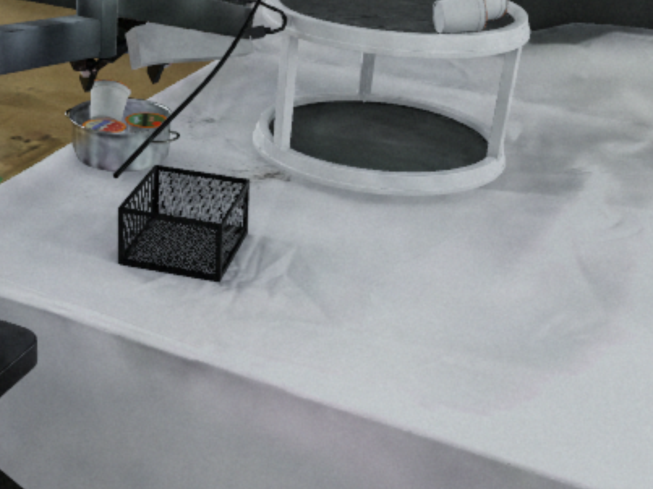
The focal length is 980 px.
Looking through the camera, the spot at pixel [637, 353] is about 86.5 centimetres away.
Looking through the camera, the spot at pixel [632, 235] is about 107.9 centimetres away.
Looking through the camera, the spot at pixel [175, 350] is about 79.0 centimetres away.
Looking through the camera, the black mesh container at pixel [123, 255] is about 90.0 centimetres away.
Looking through the camera, the spot at pixel [600, 135] is about 135.6 centimetres away.
Looking through the camera, the spot at pixel [179, 371] is about 78.2 centimetres away.
The spot at pixel [482, 243] is at a depth of 102.4 centimetres.
The spot at pixel [260, 54] sits 156.7 centimetres from the camera.
